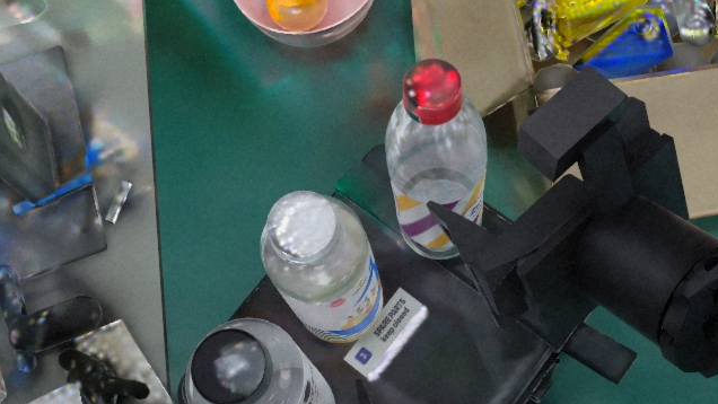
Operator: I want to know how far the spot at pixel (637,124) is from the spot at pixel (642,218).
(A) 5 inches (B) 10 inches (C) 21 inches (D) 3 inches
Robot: (D) 3 inches
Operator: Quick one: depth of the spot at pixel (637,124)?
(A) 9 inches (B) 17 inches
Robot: (B) 17 inches
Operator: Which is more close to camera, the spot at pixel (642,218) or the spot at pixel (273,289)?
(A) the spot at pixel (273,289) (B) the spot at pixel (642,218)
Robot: (B) the spot at pixel (642,218)
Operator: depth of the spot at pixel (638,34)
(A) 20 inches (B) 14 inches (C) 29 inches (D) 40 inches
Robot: (C) 29 inches
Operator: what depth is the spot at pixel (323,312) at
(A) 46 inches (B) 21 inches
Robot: (B) 21 inches
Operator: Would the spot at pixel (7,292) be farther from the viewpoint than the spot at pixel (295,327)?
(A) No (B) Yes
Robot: (B) Yes
